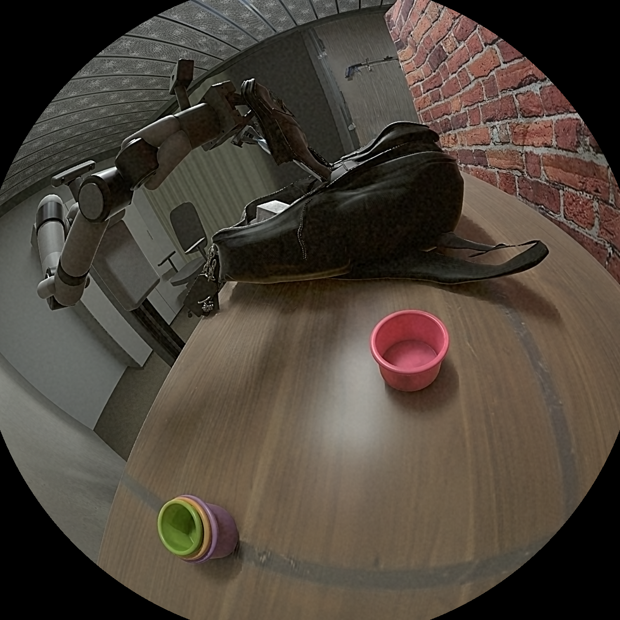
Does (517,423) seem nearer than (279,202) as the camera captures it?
Yes

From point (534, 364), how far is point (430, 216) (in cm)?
22.3

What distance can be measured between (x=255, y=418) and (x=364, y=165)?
327 millimetres

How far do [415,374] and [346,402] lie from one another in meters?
0.072

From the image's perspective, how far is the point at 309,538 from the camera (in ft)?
0.358

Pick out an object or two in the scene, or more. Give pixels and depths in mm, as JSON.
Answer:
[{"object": "purple round container", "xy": [226, 546], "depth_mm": 102}, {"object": "green round container", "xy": [176, 523], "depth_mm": 110}, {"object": "orange cup", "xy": [206, 544], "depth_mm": 88}, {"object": "pink round container", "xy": [407, 339], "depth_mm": 217}, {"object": "black backpack", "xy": [389, 226], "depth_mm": 265}]

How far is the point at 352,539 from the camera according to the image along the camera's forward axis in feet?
0.333

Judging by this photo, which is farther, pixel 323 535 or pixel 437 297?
pixel 437 297

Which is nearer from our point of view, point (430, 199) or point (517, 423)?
point (517, 423)

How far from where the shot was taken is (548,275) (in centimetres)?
19.0

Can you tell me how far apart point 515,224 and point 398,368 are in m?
0.412

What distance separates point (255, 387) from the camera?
0.242 m

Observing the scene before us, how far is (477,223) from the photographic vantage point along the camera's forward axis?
336 millimetres

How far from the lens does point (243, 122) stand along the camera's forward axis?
0.222 metres

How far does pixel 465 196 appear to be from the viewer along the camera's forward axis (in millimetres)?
441

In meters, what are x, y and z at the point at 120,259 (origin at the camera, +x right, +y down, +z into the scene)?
(-0.609, -0.161, 0.547)

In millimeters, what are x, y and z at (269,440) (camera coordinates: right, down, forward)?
(-38, 121, 188)

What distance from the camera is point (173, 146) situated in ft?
0.592
